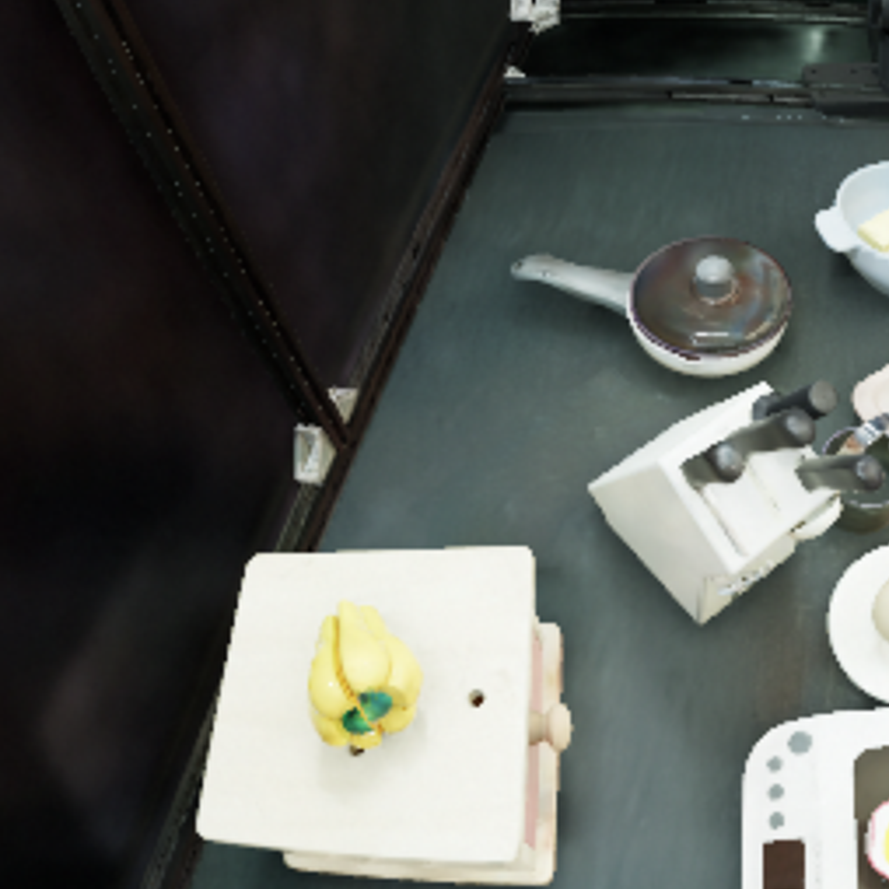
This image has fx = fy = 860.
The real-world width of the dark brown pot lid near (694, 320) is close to 11.0 centimetres.
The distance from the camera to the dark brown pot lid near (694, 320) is 54.9 centimetres.
